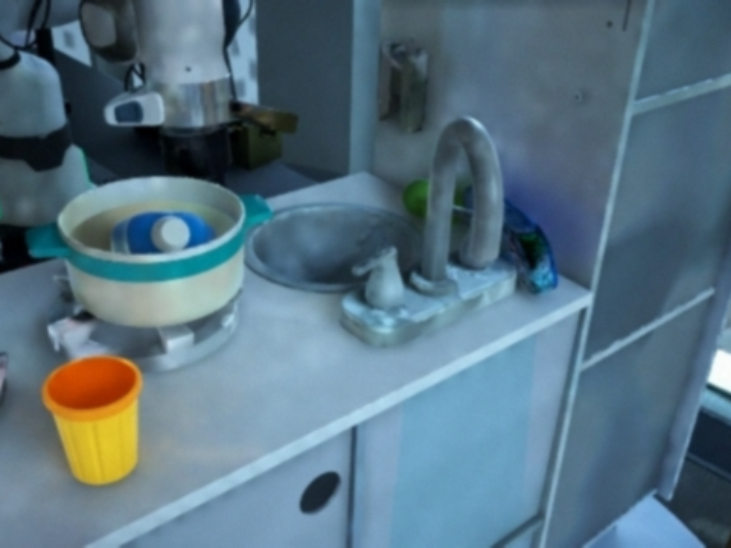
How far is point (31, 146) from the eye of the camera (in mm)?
1243

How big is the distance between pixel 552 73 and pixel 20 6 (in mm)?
820

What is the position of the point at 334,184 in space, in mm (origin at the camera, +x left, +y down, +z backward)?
(31, -90, -844)

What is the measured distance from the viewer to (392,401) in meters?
0.56

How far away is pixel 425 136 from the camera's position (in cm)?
78.6

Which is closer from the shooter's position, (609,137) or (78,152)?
(609,137)

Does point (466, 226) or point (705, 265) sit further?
point (705, 265)

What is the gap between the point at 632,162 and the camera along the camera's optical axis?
0.65 metres

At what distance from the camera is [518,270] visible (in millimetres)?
674

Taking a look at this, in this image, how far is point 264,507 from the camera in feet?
1.75

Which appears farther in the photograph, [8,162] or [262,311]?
[8,162]

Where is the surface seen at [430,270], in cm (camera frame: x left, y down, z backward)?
(-4.9, -0.3, -63.2)

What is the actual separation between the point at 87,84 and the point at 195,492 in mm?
1692

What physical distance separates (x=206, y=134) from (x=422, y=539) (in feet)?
1.55

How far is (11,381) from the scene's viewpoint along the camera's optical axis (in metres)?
0.55

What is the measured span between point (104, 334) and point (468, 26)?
38.5 centimetres

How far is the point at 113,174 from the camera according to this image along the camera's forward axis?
60.08 inches
